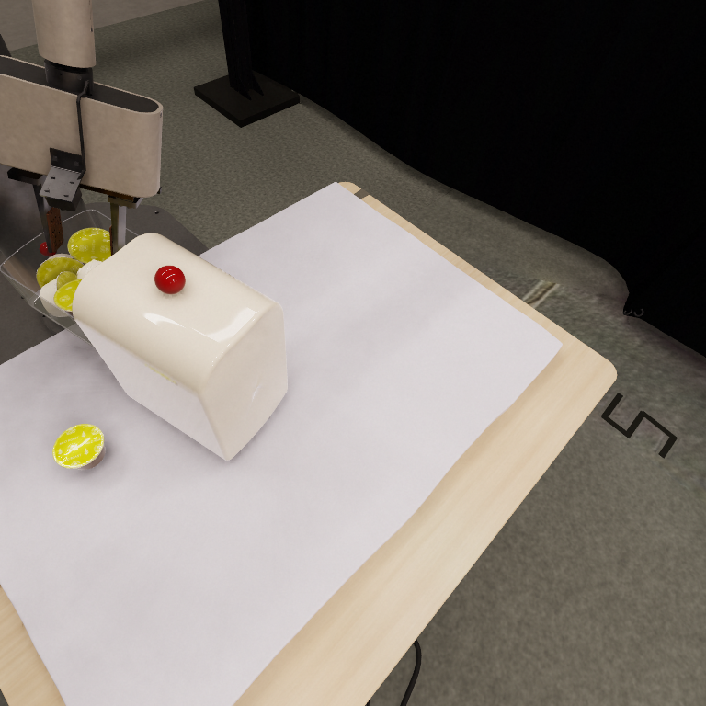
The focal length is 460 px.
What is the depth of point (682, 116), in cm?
131.1
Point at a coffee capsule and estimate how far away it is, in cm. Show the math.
Location: (87, 455)
Edge pixels: (53, 446), (104, 446)
Size in the image = 104 - 53 = 51 px
Physical size ≈ 5.4 cm
Depth = focal length · physical size / size in the image = 460 · 5.4 / 51 = 48.7 cm
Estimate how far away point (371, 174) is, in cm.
193.0
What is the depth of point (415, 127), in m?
1.768
